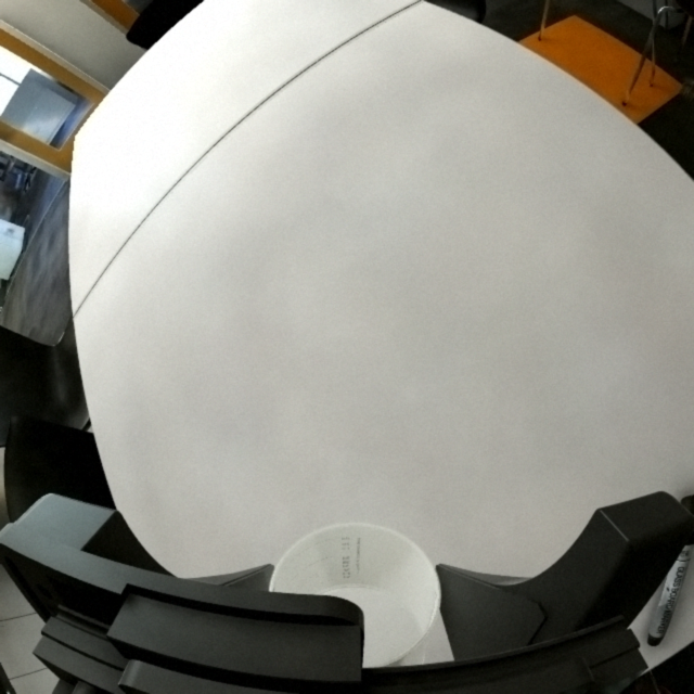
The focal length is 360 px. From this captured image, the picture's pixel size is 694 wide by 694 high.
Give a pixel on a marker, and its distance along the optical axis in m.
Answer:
[680, 565], 0.146 m

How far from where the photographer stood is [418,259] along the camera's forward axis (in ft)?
0.93

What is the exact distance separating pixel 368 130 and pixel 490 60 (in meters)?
0.17

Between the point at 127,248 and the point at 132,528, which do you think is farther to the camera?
the point at 127,248

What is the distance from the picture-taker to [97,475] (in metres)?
0.62

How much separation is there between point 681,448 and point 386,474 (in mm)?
236

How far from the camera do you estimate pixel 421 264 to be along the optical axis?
281mm

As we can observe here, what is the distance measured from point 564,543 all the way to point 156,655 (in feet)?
0.91

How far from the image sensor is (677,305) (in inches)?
7.59

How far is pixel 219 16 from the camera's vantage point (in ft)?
1.79

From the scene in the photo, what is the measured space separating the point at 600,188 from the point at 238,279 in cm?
35.2

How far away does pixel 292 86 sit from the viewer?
0.38 meters

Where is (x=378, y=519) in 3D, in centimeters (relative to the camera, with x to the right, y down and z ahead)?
(2.5, 13.7, 26.3)

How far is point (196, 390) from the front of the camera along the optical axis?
356 mm

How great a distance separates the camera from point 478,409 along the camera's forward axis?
247mm

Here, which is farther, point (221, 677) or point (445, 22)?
point (445, 22)

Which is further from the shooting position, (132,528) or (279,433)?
(132,528)

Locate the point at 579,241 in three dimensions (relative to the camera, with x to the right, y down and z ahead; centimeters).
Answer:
(18.1, -8.2, 23.2)
